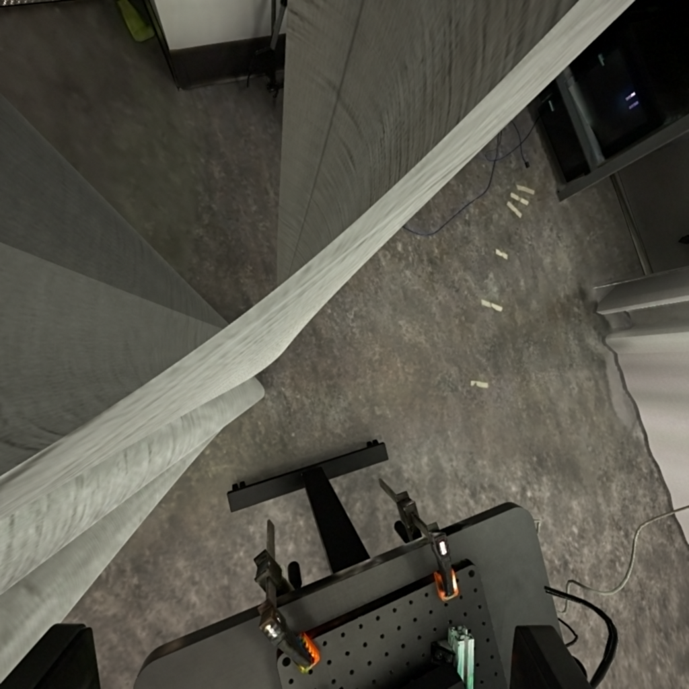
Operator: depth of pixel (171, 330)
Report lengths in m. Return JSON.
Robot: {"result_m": 0.199}
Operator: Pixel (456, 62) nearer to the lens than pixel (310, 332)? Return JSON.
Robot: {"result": true}
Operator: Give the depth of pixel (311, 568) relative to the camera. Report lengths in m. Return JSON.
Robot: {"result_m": 1.254}
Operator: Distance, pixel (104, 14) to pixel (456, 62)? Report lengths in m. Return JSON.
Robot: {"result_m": 1.884}
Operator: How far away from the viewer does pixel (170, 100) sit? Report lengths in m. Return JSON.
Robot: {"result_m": 1.228}
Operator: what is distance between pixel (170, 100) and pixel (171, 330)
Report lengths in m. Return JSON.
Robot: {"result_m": 1.512}
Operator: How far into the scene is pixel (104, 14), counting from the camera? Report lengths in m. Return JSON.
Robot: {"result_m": 1.187}
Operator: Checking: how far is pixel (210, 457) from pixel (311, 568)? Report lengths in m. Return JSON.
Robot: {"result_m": 0.607}
